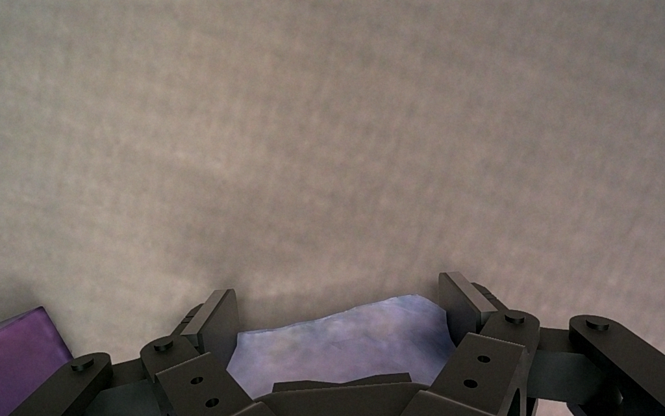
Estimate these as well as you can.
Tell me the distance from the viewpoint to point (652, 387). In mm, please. 71 mm.
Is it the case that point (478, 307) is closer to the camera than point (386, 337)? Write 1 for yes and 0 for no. 1
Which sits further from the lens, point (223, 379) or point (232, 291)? Point (232, 291).
